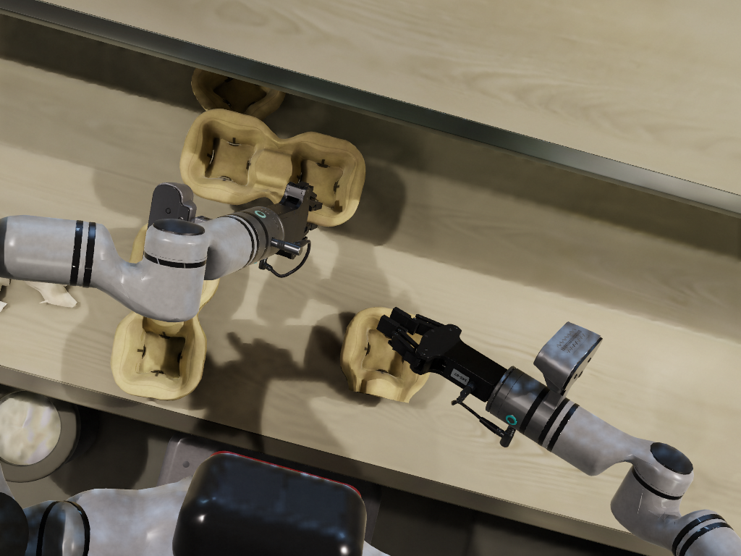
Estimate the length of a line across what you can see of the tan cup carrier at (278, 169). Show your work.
True size ≈ 22.1 cm
Edges: (183, 146), (362, 190)
Size in the image = √((362 - 183)² + (190 - 146)²) = 184 px
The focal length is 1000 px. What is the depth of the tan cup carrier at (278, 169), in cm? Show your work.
Depth = focal length · true size / size in the image = 1000 · 22.1 / 184 = 120.1 cm
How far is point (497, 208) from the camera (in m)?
1.33
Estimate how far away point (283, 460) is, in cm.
177.7
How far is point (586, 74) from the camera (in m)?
1.05
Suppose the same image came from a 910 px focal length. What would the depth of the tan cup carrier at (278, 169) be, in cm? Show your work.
Depth = focal length · true size / size in the image = 910 · 22.1 / 184 = 109.3 cm
